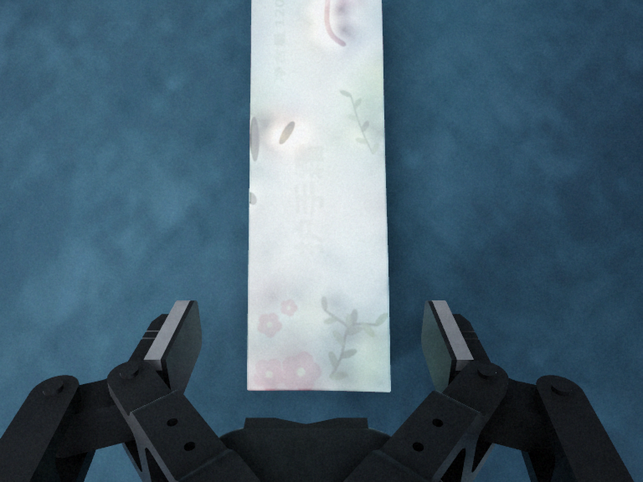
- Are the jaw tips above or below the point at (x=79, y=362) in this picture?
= above
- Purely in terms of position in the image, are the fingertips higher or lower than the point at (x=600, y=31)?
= lower
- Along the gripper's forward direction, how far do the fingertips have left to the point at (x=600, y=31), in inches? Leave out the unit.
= 4.7
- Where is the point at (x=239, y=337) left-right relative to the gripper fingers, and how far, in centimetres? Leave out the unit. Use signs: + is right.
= -3.8
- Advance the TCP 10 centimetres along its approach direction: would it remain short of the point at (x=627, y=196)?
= nope
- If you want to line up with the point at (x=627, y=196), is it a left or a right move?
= right
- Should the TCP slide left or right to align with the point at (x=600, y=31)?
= right
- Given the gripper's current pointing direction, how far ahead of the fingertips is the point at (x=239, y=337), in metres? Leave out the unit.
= 0.038
